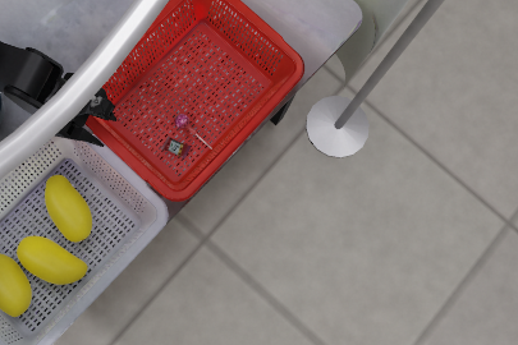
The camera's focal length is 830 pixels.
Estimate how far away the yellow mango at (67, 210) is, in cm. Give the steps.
Actual size ≈ 12.2 cm
Opposite edges: (47, 179), (86, 237)
Apparent size = √((86 − 47)² + (237 − 179)²) = 70 px
Distance from the camera = focal length × actual size ÷ apparent size = 830 × 12.2 ÷ 70 = 144.7 cm
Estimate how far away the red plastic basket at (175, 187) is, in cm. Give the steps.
Actual size ≈ 35.5 cm
Opposite edges: (124, 162), (258, 15)
Apparent size = √((258 − 124)² + (162 − 15)²) = 199 px
Distance from the camera = focal length × actual size ÷ apparent size = 830 × 35.5 ÷ 199 = 148.1 cm
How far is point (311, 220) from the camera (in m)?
2.255
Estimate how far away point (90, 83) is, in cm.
43.3
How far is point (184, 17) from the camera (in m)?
1.594
